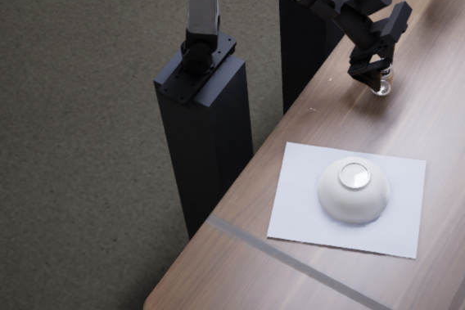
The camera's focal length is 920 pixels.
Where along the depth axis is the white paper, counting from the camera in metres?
1.73 m

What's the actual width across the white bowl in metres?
0.13 m

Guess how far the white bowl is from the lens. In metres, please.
1.71 m

